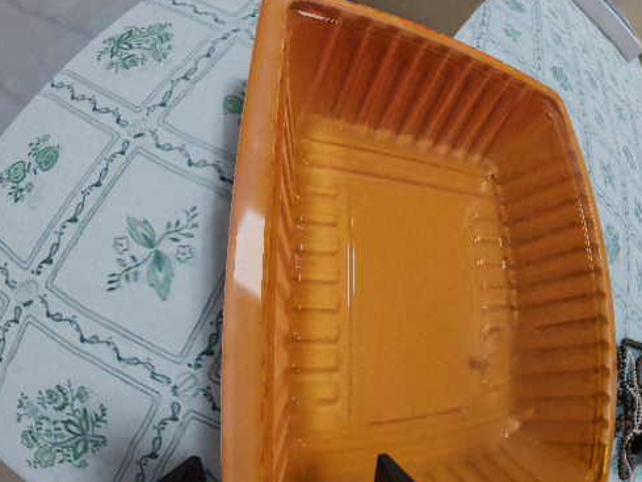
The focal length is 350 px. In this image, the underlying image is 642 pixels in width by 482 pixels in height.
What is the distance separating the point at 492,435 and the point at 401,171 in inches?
6.78

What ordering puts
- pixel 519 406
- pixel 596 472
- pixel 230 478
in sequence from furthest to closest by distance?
pixel 519 406 → pixel 596 472 → pixel 230 478

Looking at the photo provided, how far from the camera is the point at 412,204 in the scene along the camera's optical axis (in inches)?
7.82

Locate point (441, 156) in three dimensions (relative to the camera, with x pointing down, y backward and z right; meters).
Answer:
(-0.055, -0.218, 0.080)

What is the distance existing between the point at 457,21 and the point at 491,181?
134mm

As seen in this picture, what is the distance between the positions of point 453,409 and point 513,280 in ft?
0.299

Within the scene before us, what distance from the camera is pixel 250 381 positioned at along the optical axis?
0.089m

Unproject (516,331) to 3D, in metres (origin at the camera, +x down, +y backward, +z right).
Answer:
(0.058, -0.197, 0.126)

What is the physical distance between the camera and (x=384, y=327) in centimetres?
17.2

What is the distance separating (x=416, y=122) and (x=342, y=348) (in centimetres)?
13.7

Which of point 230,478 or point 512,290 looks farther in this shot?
point 512,290

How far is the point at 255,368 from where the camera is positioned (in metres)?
0.090

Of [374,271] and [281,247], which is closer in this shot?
[281,247]

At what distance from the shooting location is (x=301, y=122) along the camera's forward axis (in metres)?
0.187

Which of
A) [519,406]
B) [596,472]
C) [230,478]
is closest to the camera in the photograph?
[230,478]

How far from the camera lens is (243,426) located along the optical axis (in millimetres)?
84

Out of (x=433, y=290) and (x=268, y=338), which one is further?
(x=433, y=290)

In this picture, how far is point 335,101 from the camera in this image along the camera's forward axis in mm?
183

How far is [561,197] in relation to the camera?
0.185m

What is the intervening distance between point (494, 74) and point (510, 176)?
0.245 ft

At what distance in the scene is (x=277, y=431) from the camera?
115mm

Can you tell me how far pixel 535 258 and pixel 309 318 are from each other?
0.486 feet

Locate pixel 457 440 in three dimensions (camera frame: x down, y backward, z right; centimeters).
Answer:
(11.4, -16.8, 7.9)
